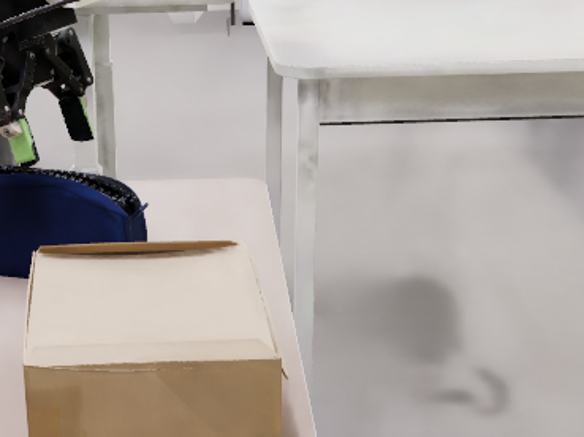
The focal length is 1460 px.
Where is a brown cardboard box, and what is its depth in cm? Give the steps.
Location: (151, 366)
Edges: (22, 361), (281, 351)
Size in the image = sqrt((281 - 22)^2 + (361 - 351)^2) = 259 px
Physical size: about 18.3 cm
Depth = focal length * physical size / size in the image = 1460 * 18.3 / 259 = 103.2 cm
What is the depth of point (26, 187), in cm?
141.1
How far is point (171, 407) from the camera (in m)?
1.05
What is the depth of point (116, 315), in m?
1.13
